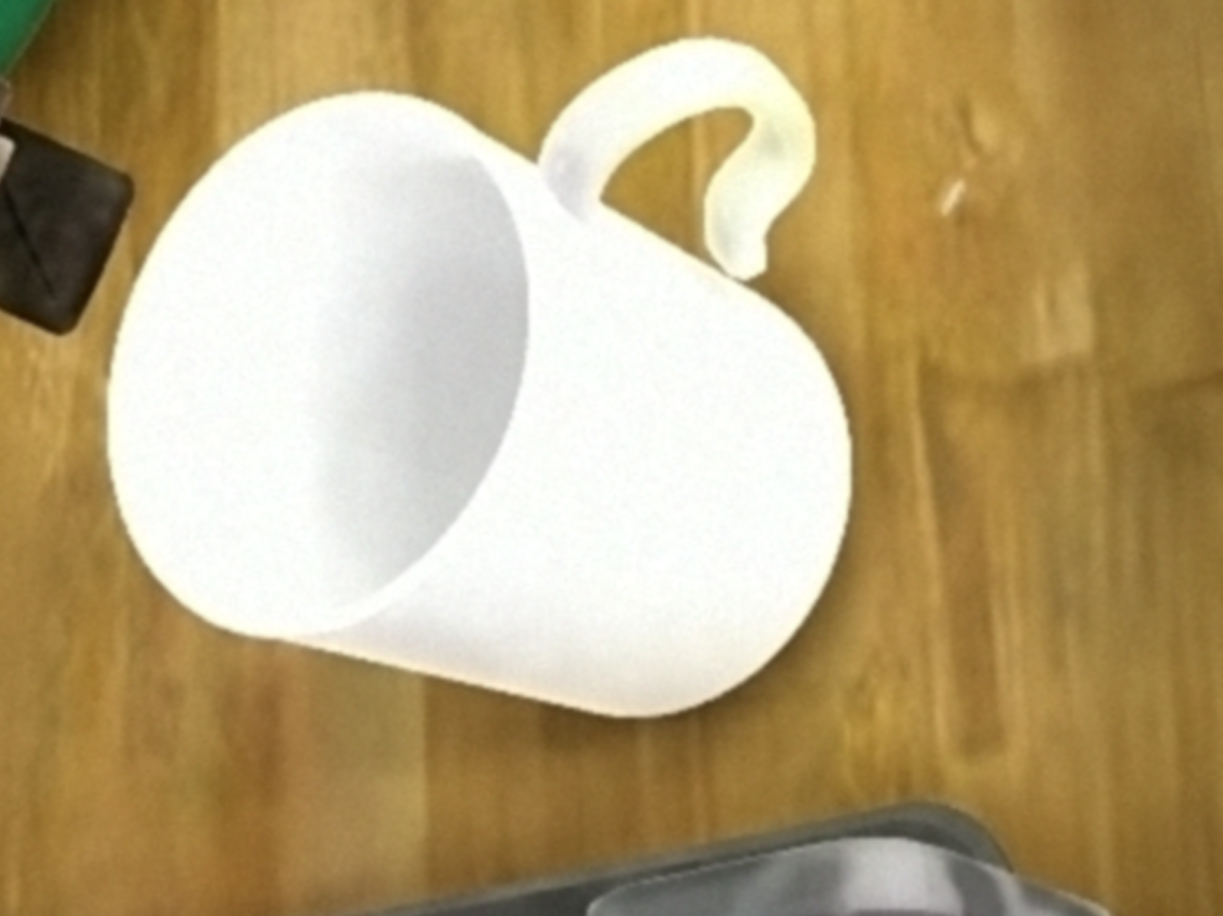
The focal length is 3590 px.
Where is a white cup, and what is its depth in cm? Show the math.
Pixel: (425, 317)
Edges: (107, 441), (821, 360)
Apparent size = sqrt((821 - 107)^2 + (441 - 360)^2) = 719 px
True size: about 9.9 cm
Depth = focal length * true size / apparent size = 3590 * 9.9 / 719 = 49.4 cm
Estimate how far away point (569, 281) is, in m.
0.446
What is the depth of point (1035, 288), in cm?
49.6
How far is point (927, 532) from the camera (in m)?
0.496
